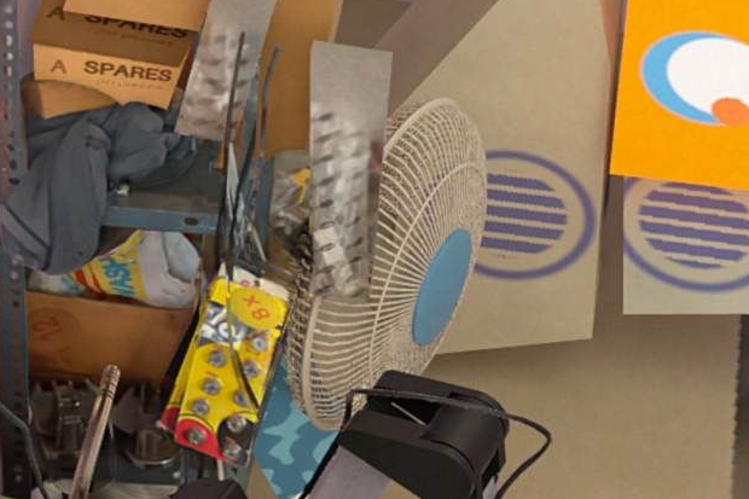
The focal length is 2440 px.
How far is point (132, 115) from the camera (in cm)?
264.2
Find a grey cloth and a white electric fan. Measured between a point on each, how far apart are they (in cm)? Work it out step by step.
Grey cloth: at (67, 156), depth ≈ 265.1 cm
White electric fan: at (435, 282), depth ≈ 277.0 cm
Difference across the image ≈ 42.8 cm
Depth difference = 277.0 - 265.1 = 11.9 cm
Straight-line distance = √(difference across the image² + depth difference²) = √(42.8² + 11.9²) = 44.4 cm
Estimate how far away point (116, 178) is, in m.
2.67
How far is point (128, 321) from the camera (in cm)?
285.2
